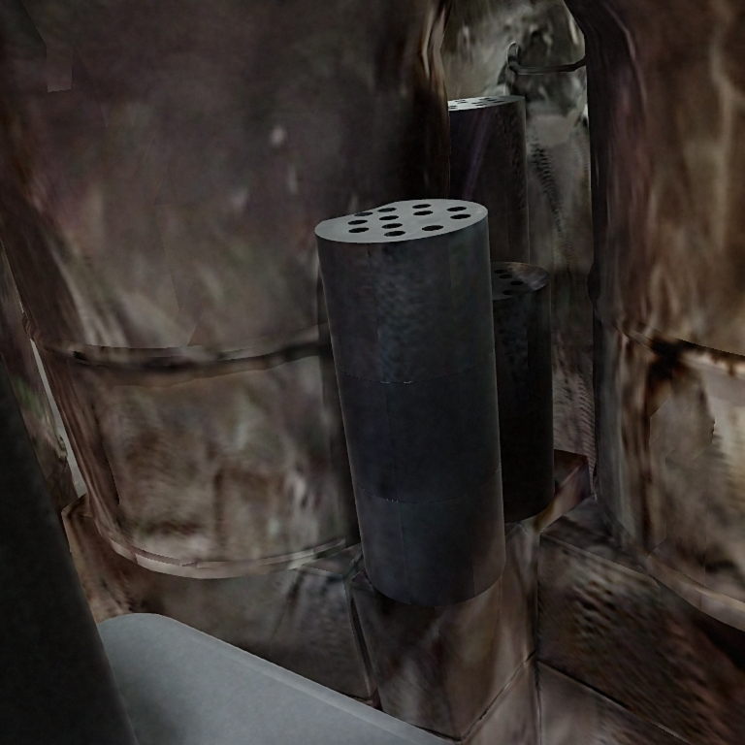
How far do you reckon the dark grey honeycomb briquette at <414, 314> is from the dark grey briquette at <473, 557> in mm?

That's roughly 189 mm.

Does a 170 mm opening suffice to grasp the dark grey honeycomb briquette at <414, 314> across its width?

yes

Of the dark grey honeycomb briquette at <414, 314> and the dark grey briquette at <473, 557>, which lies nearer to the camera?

I'd say the dark grey honeycomb briquette.

